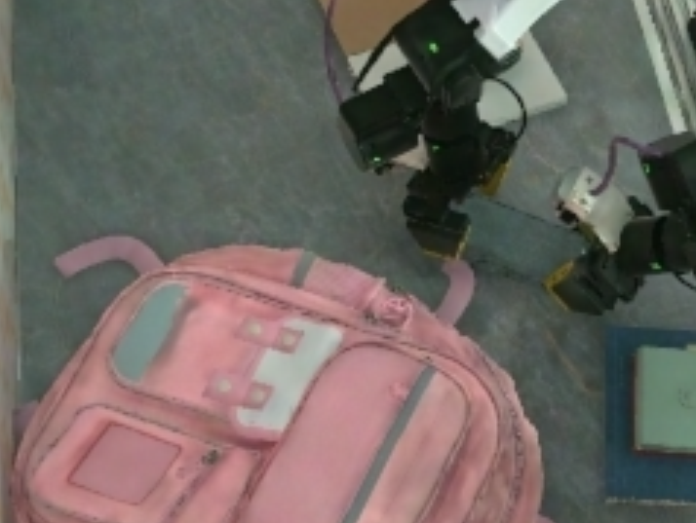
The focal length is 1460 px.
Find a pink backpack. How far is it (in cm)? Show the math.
Position in the image: (188, 439)
Edges: (14, 502), (514, 382)
Apparent span = sqrt((514 - 14)^2 + (502 - 382)^2) = 514 px
Real span ≈ 45.3 cm
Depth = focal length * real span / apparent span = 1460 * 45.3 / 514 = 128.7 cm
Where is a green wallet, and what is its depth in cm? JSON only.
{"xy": [668, 419], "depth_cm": 137.2}
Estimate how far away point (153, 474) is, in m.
1.280
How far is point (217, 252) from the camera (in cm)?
143.9
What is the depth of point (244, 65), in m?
1.604
